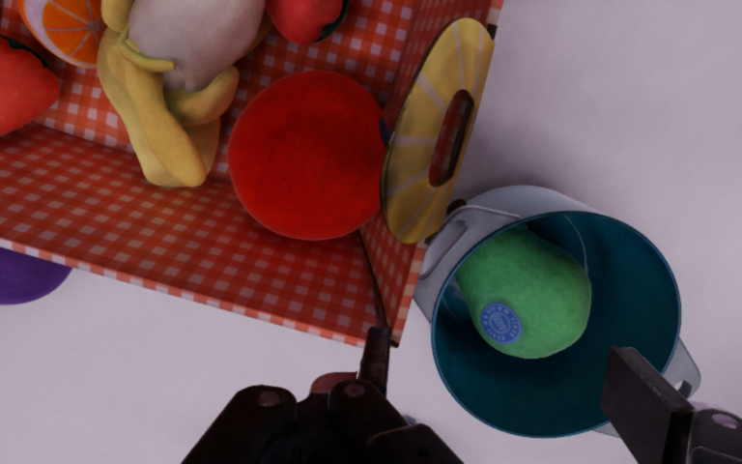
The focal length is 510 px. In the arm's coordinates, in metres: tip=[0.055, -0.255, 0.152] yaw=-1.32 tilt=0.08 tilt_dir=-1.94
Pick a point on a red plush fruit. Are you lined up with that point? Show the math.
Red plush fruit: pixel (311, 139)
Spot straight below the gripper: (438, 237)
Offset right in the picture ≈ -0.067 m
Offset up in the picture ≈ 0.061 m
Picture right, in the arm's axes = (cos(yaw), sin(yaw)) = (cos(-1.32), sin(-1.32)) = (0.248, -0.969)
Picture up, in the arm's axes = (-sin(yaw), cos(yaw)) = (0.969, 0.248)
Move = offset right × picture right + offset up × picture up = -0.067 × (0.248, -0.969) + 0.061 × (0.969, 0.248) = (0.042, 0.080) m
Target = tip + move = (0.055, -0.255) + (0.042, 0.080) = (0.097, -0.175) m
Distance to move = √(0.042² + 0.080²) = 0.090 m
Lined up (within 0.02 m)? 0.090 ≥ 0.02, so no
